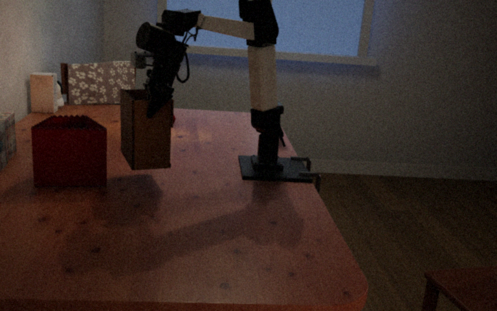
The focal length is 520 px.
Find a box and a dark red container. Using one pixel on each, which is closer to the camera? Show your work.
Box: at (45, 102), depth ≈ 203.9 cm
Dark red container: at (77, 142), depth ≈ 130.3 cm
Compare the depths: 130.3 < 203.9
Closer: dark red container
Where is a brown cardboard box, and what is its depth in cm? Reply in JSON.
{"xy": [144, 135], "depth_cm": 130.5}
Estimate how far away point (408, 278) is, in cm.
250.6
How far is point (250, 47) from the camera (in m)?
1.437
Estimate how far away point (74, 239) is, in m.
1.067
